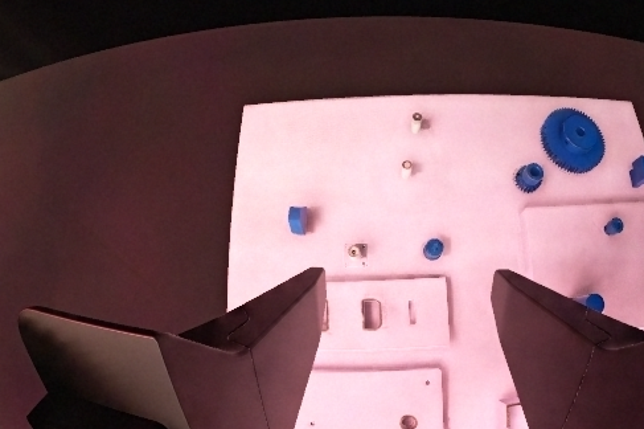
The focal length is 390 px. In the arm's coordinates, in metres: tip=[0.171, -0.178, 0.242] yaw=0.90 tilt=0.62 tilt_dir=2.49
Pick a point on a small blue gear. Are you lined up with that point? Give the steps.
Small blue gear: at (530, 182)
Going straight down, the gripper lands at: (396, 312)
Gap right in the picture ≈ 0.104 m
Gap up in the picture ≈ 0.099 m
Picture right, in the arm's axes = (cos(yaw), sin(yaw)) = (cos(0.90), sin(0.90)) = (0.622, 0.783)
Picture up, in the arm's axes = (-sin(yaw), cos(yaw)) = (-0.783, 0.622)
Move = gap right × picture right + gap up × picture up = 0.104 × (0.622, 0.783) + 0.099 × (-0.783, 0.622) = (-0.013, 0.143) m
Goal = tip + move = (0.171, -0.178) + (-0.013, 0.143) = (0.158, -0.035) m
Distance to move = √((-0.013)² + 0.143²) = 0.144 m
Lined up (within 0.02 m)? 0.144 ≥ 0.02, so no
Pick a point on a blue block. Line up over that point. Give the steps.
Blue block: at (636, 174)
Going straight down, the gripper lands at: (396, 312)
Gap right in the picture ≈ 0.214 m
Gap up in the picture ≈ 0.111 m
Picture right, in the arm's axes = (cos(yaw), sin(yaw)) = (cos(0.90), sin(0.90)) = (0.622, 0.783)
Picture up, in the arm's axes = (-sin(yaw), cos(yaw)) = (-0.783, 0.622)
Move = gap right × picture right + gap up × picture up = 0.214 × (0.622, 0.783) + 0.111 × (-0.783, 0.622) = (0.046, 0.237) m
Goal = tip + move = (0.171, -0.178) + (0.046, 0.237) = (0.217, 0.059) m
Distance to move = √(0.046² + 0.237²) = 0.241 m
Lined up to begin with (within 0.02 m)? 0.241 ≥ 0.02, so no
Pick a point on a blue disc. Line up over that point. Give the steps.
Blue disc: at (575, 129)
Going straight down, the gripper lands at: (396, 312)
Gap right in the picture ≈ 0.151 m
Gap up in the picture ≈ 0.147 m
Picture right, in the arm's axes = (cos(yaw), sin(yaw)) = (cos(0.90), sin(0.90)) = (0.622, 0.783)
Picture up, in the arm's axes = (-sin(yaw), cos(yaw)) = (-0.783, 0.622)
Move = gap right × picture right + gap up × picture up = 0.151 × (0.622, 0.783) + 0.147 × (-0.783, 0.622) = (-0.021, 0.210) m
Goal = tip + move = (0.171, -0.178) + (-0.021, 0.210) = (0.150, 0.032) m
Distance to move = √((-0.021)² + 0.210²) = 0.211 m
Lined up to begin with (within 0.02 m)? 0.211 ≥ 0.02, so no
